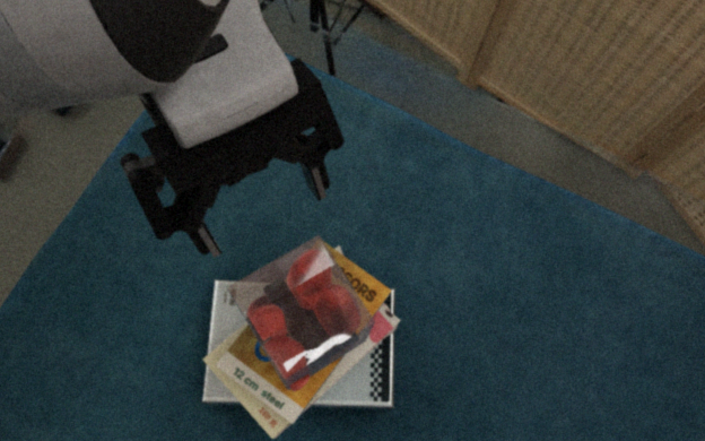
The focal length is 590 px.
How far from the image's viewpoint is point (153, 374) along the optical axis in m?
0.63

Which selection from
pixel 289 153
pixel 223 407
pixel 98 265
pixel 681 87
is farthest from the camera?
pixel 681 87

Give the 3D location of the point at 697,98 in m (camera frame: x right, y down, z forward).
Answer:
(0.746, -0.263, 1.259)

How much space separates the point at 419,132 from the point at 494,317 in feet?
0.81

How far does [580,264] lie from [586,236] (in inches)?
1.45

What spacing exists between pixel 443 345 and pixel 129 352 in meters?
0.34

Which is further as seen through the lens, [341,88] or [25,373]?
[341,88]

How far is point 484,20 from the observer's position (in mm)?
1412

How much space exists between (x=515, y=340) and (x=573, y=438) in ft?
0.39

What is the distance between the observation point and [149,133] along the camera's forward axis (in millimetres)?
301

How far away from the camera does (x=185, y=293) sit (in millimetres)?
663

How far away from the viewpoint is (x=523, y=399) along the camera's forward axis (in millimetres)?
641

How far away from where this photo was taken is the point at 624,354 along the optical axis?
0.66 metres

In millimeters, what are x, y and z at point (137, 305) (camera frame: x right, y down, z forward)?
(-234, 93, 655)

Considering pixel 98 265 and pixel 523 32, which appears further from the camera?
pixel 523 32

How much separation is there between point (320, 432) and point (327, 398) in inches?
2.35

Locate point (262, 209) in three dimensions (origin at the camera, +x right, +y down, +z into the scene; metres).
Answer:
(-0.104, -0.012, 0.701)

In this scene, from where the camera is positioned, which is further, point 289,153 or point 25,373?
point 25,373

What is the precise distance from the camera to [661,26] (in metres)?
1.17

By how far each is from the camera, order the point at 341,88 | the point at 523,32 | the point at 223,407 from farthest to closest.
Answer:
the point at 523,32
the point at 341,88
the point at 223,407

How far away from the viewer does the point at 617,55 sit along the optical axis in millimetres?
1285

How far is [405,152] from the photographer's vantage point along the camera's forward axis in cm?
73.6

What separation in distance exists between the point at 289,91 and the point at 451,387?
1.481ft
